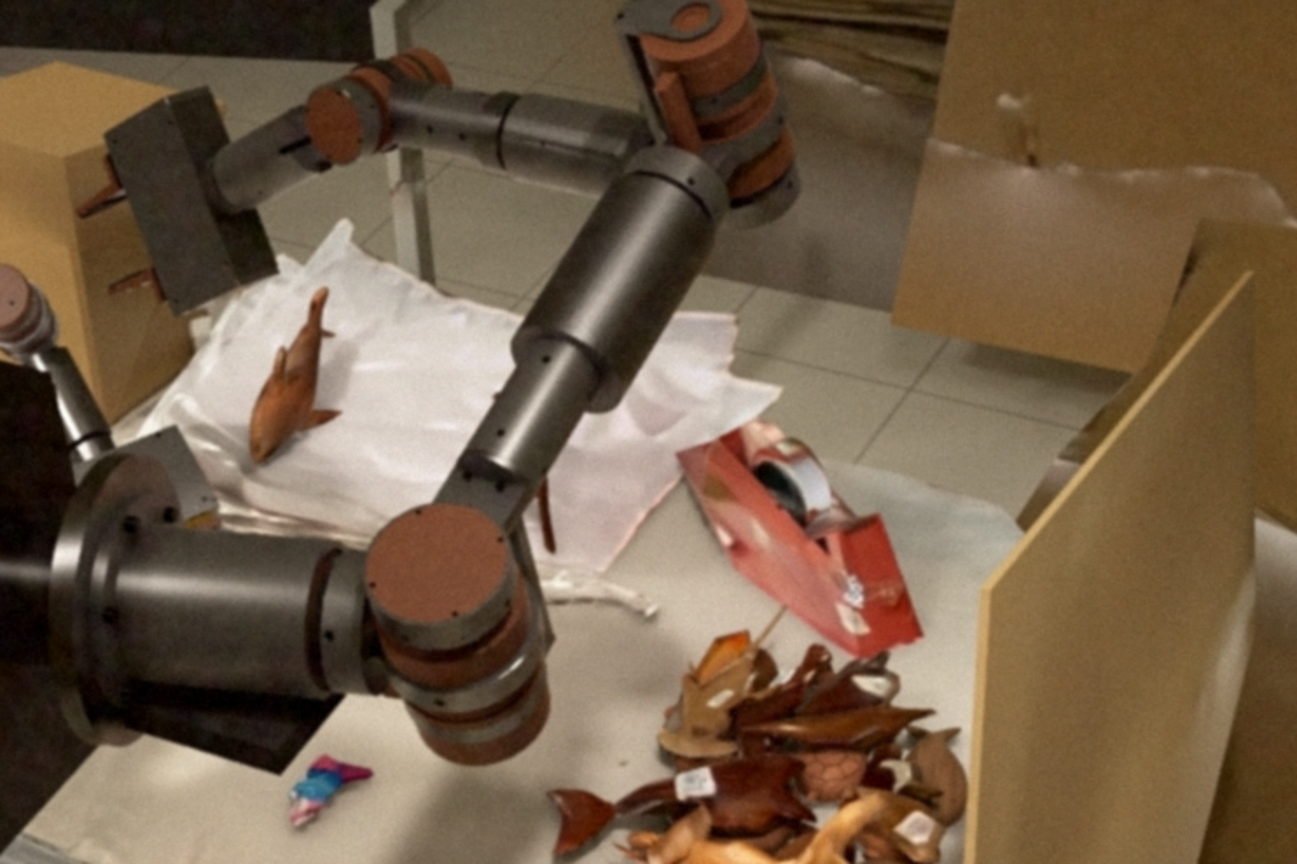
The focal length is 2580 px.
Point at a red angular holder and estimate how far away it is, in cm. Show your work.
Location: (783, 511)
Endpoints: (760, 587), (842, 499)
Size in the image = sqrt((842 - 760)**2 + (587 - 499)**2) = 120 px
Physical size ~ 10.3 cm
Depth = focal length * physical size / size in the image = 2580 * 10.3 / 120 = 221.5 cm
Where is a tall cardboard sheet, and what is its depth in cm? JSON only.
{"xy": [1091, 838], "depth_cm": 193.7}
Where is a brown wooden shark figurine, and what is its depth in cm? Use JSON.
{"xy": [291, 415], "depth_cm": 239.9}
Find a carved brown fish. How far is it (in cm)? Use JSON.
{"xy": [850, 728], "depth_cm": 204.3}
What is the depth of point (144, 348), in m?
2.495
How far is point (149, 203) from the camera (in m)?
1.898
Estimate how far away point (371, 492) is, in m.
2.383
